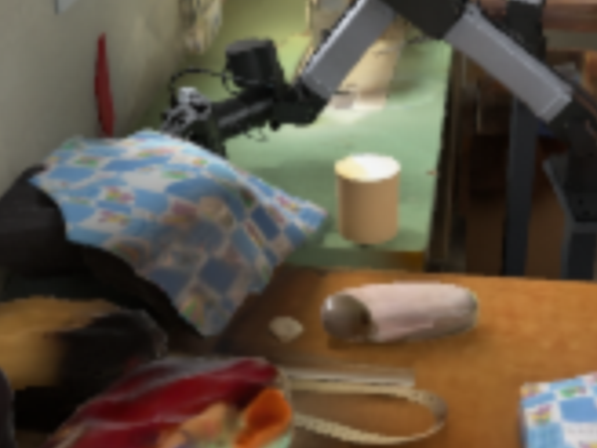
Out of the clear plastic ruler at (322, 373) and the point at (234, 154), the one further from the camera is the point at (234, 154).
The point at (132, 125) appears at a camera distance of 1.90 m.
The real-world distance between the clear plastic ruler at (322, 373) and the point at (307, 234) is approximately 0.25 m.
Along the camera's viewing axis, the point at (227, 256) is 1.33 m out.
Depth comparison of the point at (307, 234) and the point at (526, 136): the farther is the point at (526, 136).
